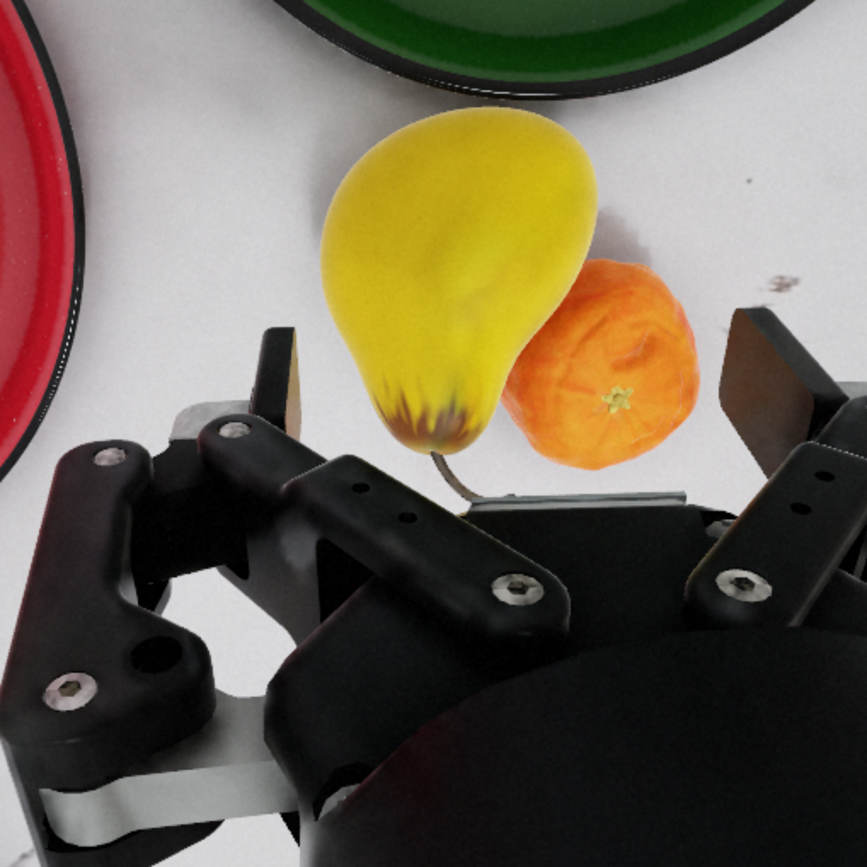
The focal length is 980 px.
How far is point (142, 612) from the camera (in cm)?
11.6
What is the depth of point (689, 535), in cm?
12.8
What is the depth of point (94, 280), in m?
0.309
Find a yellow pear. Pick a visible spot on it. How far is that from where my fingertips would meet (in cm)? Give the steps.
Where the fingertips would meet: pixel (501, 334), depth ~ 20.5 cm
Yellow pear: pixel (447, 276), depth ~ 23.5 cm
Forward = object depth - fingertip depth = 23.5 - 20.5 = 3.0 cm
Right of the fingertips ~ -0.8 cm
Down from the fingertips ~ -1.7 cm
Distance = sqrt(forward**2 + right**2 + down**2) = sqrt(3.0**2 + (-0.8)**2 + (-1.7)**2) = 3.5 cm
